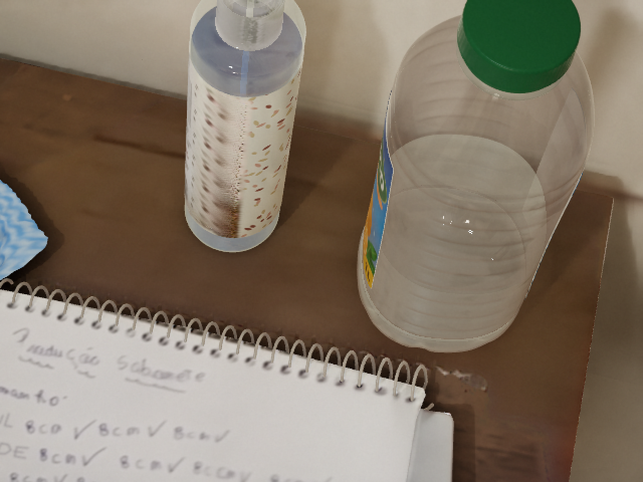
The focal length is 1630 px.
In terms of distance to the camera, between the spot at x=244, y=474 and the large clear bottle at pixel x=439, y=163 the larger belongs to the spot at x=244, y=474.
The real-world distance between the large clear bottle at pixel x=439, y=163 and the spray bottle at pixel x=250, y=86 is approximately 3.4 inches.
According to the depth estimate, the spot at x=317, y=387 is 29.2 inches from the camera.
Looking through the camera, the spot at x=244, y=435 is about 28.7 inches away.
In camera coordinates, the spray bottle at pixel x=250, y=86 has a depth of 25.6 inches.
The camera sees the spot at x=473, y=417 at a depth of 30.2 inches.
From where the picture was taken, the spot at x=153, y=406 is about 28.8 inches away.
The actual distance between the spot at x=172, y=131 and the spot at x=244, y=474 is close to 7.5 inches.
